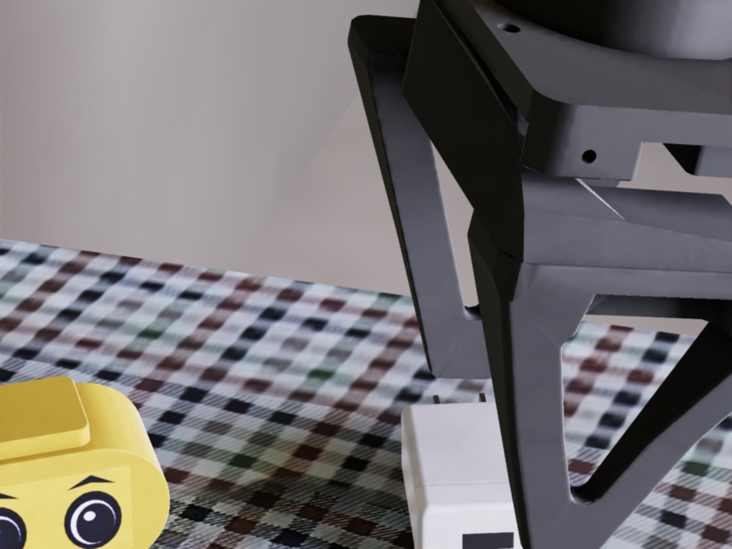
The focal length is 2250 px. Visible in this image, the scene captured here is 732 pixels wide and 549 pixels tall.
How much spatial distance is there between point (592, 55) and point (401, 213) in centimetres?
8.9

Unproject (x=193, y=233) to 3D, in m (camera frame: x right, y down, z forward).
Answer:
(-0.159, -0.038, 2.074)

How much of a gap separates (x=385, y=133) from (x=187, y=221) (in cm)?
161.0

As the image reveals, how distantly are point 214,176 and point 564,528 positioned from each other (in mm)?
1701

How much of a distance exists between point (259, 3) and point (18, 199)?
21.78 inches

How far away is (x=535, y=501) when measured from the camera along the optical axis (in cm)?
41.7

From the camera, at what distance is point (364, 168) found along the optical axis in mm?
2391

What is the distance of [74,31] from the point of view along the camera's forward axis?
1.743 m

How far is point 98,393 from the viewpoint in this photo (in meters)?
0.586

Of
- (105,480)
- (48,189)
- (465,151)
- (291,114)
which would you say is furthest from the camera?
(291,114)

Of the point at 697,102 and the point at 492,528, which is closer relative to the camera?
the point at 697,102

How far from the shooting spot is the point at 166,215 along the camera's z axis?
1997 mm

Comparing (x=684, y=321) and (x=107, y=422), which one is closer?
(x=107, y=422)

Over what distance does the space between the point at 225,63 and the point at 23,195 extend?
447 millimetres

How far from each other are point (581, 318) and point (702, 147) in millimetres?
51

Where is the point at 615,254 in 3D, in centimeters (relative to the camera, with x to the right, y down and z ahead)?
(4.1, -0.3, 37.3)

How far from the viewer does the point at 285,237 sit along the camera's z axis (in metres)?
2.263

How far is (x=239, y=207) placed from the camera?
2.193 m

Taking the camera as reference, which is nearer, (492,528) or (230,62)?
(492,528)

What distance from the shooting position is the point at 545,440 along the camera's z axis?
1.335 ft

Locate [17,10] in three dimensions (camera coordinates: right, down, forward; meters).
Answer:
(-0.254, -0.192, 1.636)

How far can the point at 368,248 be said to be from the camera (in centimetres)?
224.1

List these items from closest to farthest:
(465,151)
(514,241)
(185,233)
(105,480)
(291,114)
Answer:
1. (514,241)
2. (465,151)
3. (105,480)
4. (185,233)
5. (291,114)
